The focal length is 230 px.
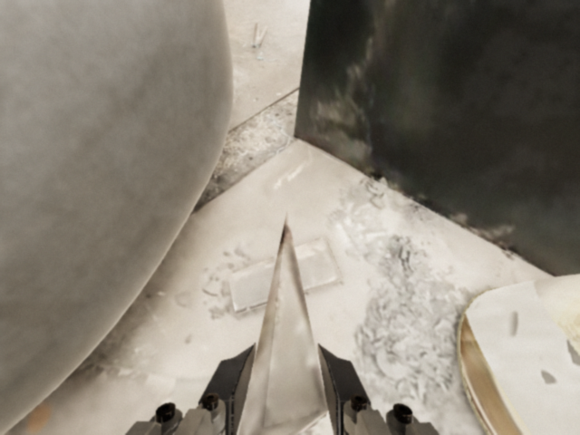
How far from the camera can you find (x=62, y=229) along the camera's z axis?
0.099 meters

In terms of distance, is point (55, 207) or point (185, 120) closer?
point (55, 207)

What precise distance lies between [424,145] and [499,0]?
11.4 centimetres

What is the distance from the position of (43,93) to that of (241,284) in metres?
0.187

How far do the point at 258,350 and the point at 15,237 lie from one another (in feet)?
0.391

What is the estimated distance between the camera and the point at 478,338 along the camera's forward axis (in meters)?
0.204

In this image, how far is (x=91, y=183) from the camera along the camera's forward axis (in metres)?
0.105

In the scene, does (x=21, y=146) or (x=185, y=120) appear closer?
(x=21, y=146)

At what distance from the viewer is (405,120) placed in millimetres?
234

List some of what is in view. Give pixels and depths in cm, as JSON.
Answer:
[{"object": "small triangular offcut", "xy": [284, 410], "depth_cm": 11.2}]

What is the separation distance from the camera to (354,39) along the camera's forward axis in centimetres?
20.7

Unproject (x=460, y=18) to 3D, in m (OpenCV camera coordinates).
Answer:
(0.122, -0.141, 0.162)

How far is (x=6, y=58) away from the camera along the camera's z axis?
2.84 inches

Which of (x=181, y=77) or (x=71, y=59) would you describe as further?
(x=181, y=77)

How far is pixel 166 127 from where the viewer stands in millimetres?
139

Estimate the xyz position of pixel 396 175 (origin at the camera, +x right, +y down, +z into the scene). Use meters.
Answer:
(0.135, -0.053, 0.288)

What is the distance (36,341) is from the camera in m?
0.108

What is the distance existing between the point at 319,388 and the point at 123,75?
180 mm
